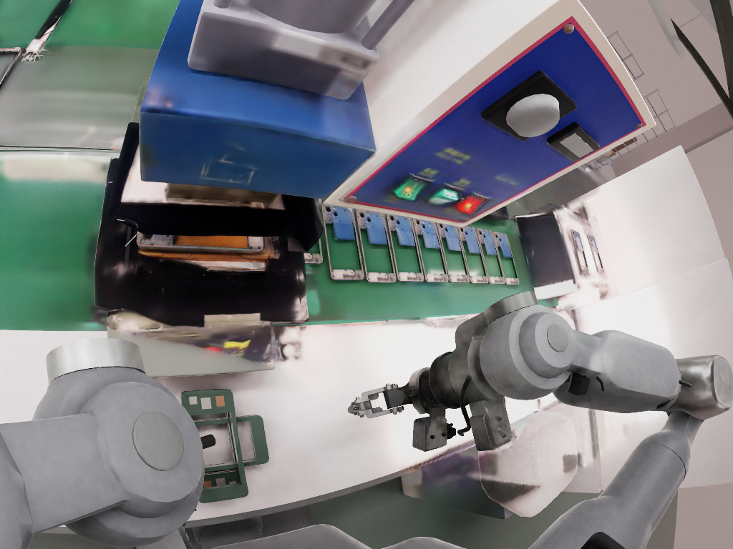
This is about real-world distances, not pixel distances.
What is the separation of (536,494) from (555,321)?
1.010 metres

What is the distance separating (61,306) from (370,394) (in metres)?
0.492

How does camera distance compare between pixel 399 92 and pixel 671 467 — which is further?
pixel 671 467

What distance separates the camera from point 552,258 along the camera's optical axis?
3.590 ft

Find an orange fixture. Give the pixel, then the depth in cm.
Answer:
(135, 261), 37.9 cm

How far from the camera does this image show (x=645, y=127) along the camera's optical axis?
0.678 feet

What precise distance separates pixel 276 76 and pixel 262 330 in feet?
1.135

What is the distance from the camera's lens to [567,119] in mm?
200

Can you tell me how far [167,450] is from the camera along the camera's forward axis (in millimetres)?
121

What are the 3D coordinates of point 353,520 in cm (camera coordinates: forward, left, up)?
(125.1, 5.2, -103.4)

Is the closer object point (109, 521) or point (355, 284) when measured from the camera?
point (109, 521)

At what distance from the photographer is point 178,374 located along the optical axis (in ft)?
1.262

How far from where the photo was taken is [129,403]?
11.9cm

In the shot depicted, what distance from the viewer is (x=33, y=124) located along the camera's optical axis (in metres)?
0.426

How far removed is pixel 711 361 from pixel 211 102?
0.616 meters

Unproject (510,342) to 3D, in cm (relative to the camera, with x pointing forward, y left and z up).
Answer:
(29.8, -12.8, -6.0)

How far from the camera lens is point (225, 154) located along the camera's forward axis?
0.201 meters

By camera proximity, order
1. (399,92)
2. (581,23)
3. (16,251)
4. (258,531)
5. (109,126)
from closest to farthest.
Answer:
(581,23) < (399,92) < (16,251) < (109,126) < (258,531)
